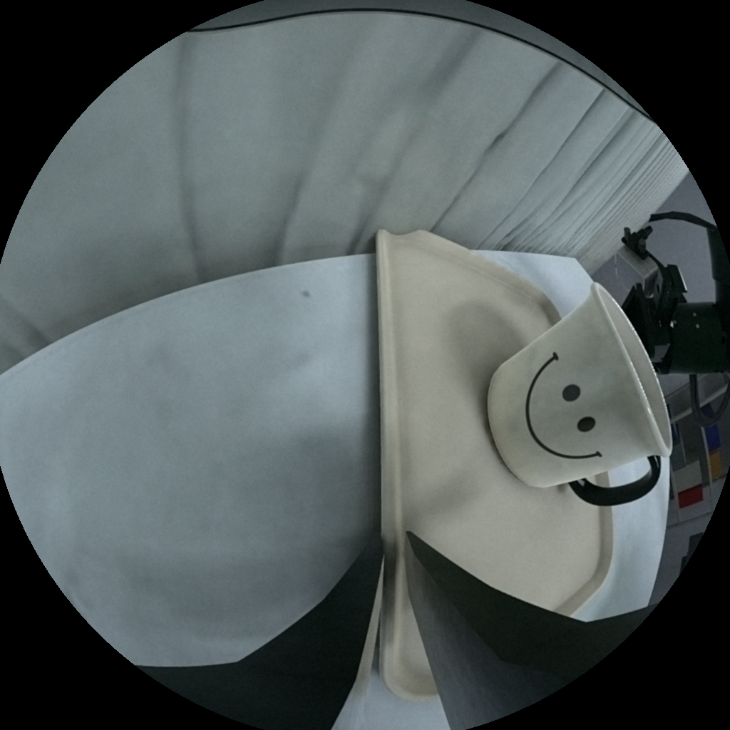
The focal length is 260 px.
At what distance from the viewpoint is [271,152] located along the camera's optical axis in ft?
0.230

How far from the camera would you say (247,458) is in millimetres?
75

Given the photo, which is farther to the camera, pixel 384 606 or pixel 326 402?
pixel 326 402

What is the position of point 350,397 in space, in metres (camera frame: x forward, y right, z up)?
(0.099, -0.006, -0.012)

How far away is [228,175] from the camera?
0.069 metres

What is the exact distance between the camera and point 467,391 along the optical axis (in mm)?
117

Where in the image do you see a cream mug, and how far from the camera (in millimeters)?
[582,396], 66 millimeters

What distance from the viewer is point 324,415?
0.301 feet

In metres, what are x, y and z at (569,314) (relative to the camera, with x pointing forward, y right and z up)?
(0.084, 0.085, 0.021)

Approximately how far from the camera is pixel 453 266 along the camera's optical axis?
169 millimetres

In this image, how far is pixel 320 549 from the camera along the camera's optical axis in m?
0.068

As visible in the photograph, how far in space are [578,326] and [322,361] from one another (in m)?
0.100

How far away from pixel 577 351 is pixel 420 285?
0.309ft

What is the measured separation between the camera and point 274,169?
78 millimetres

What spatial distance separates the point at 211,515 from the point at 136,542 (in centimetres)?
3.1

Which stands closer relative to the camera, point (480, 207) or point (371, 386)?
point (371, 386)

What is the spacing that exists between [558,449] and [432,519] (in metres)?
0.055

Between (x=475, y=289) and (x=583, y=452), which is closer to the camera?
(x=583, y=452)
